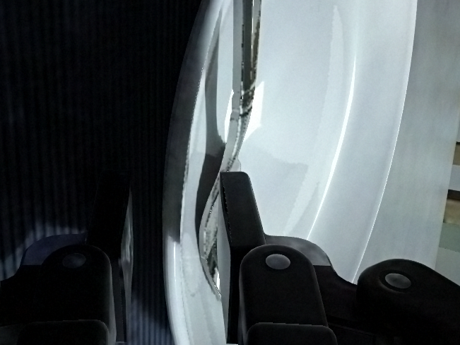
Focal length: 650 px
Could you estimate how far the spot at (x=155, y=257) is from the fingertips of the gripper?
Approximately 3.8 centimeters.
how far do I still have to push forward to be even with the spot at (x=154, y=279)
Estimated 2.3 centimeters.
what in-plane offset gets the end effector aligned with the spot at (x=154, y=279) in the wrist cam view
0.6 centimeters left and 3.6 centimeters down.
how far sideways is the spot at (x=217, y=80) from the tool tip
About 1.2 centimeters right.
The spot at (x=217, y=80): still ahead of the fingertips after they advance 1 centimeter in the direction they face?
Yes
How big a vertical shift, in the gripper's own frame, aims the gripper at the spot at (x=217, y=80)?
Moving 2.3 centimeters up aligns it.
